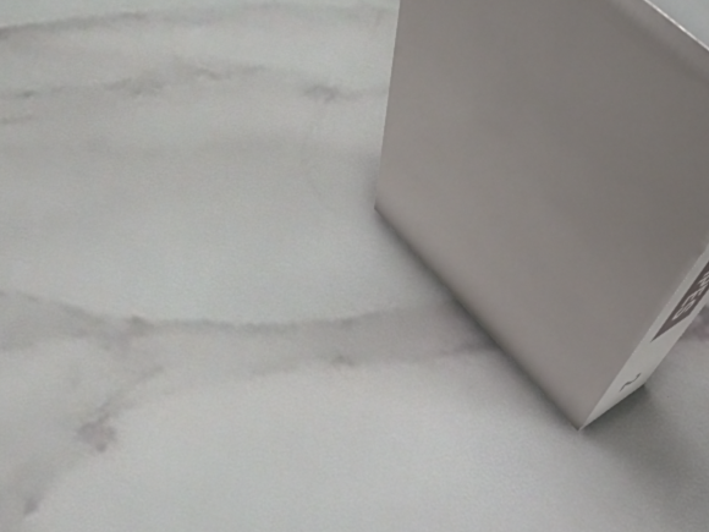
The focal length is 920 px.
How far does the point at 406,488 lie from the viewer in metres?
0.41

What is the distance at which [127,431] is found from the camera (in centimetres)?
41.2

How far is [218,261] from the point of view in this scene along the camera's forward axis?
462mm

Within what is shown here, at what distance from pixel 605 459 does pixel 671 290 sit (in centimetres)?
12.8

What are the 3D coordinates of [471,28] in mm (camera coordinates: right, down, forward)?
(42, -86, 335)

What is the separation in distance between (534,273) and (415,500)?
11.2cm

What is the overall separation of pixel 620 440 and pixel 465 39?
19.9 cm

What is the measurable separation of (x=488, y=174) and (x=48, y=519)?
23.6 centimetres

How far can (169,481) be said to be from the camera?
0.40 m

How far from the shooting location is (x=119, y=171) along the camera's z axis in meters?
0.49

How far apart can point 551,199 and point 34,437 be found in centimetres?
24.8

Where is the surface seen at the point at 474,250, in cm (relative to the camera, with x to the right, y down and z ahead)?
(5.4, -0.7, 41.6)

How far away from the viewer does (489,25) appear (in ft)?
1.07

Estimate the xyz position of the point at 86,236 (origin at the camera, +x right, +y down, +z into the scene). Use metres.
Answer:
(-0.137, -0.015, 0.465)

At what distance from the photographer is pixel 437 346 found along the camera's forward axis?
1.454ft

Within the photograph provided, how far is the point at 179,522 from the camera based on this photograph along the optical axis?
1.283ft

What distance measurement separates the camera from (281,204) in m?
0.48

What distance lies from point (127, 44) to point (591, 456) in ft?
1.13
